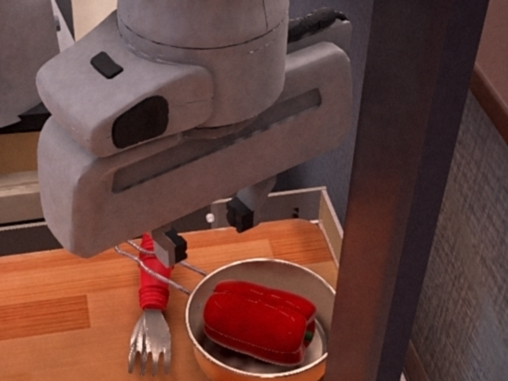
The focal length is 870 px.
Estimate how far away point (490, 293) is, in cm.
44.0
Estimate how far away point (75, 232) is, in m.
0.467
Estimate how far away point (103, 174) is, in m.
0.446
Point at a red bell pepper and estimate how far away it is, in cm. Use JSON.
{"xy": [244, 329], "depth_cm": 54.0}
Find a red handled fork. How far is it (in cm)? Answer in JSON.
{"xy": [149, 294], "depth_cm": 58.5}
